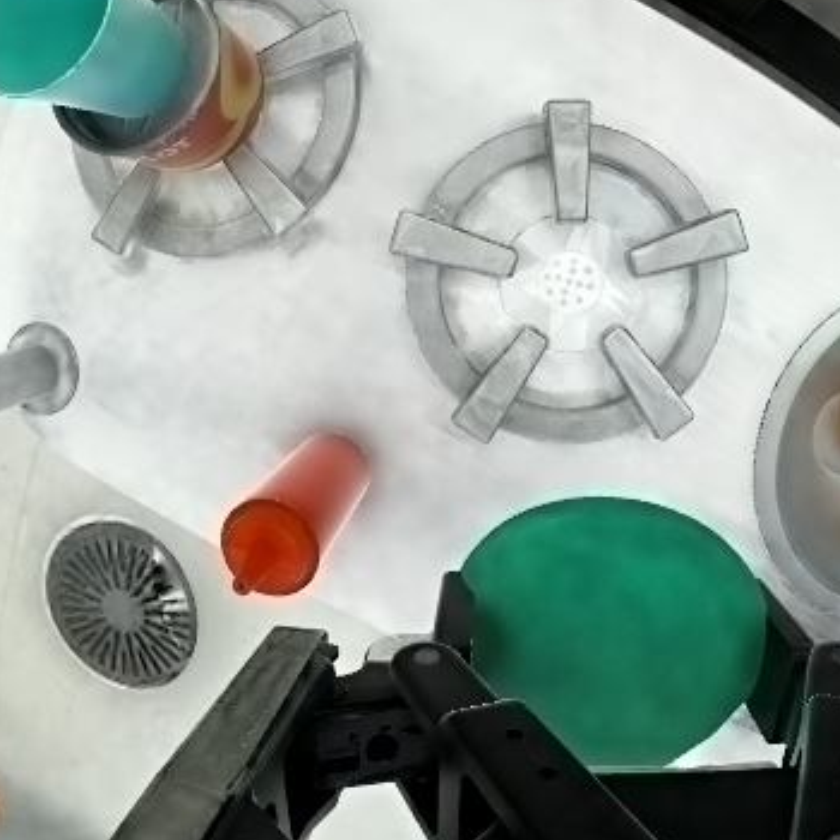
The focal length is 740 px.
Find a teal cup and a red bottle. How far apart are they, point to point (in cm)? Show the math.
Teal cup: at (118, 34), depth ≈ 15.9 cm
Red bottle: at (282, 550), depth ≈ 23.0 cm
Difference across the image ≈ 14.4 cm
Depth difference = 23.0 - 15.9 = 7.1 cm
Total distance = sqrt(difference across the image^2 + depth difference^2) = sqrt(14.4^2 + 7.1^2) = 16.1 cm
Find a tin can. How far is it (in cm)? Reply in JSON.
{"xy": [236, 66], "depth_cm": 22.4}
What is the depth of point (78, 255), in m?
0.302
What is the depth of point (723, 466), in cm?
31.1
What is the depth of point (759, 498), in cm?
31.0
